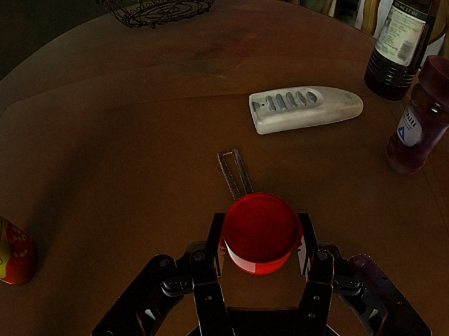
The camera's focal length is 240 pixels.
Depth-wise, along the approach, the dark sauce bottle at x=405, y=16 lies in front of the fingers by 12 cm.
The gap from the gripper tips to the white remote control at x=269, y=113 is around 12 cm.
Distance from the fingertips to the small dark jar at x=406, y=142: 15 cm.
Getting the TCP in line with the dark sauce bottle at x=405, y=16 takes 16 cm right and 18 cm up.
